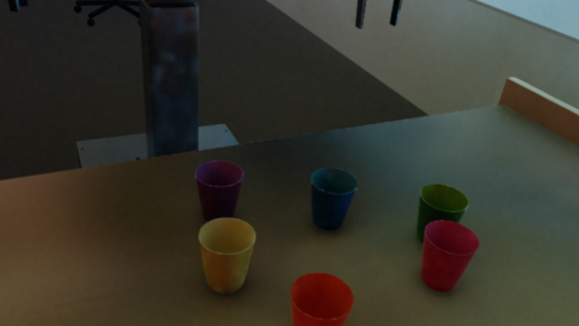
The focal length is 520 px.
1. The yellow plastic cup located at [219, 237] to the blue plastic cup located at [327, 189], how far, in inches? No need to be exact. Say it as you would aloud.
nine inches
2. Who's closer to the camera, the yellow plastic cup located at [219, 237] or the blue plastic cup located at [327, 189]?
the yellow plastic cup
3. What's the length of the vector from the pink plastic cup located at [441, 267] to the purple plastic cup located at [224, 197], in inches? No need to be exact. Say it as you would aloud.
thirteen inches
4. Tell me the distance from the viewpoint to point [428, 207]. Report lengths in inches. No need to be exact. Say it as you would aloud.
thirty-two inches
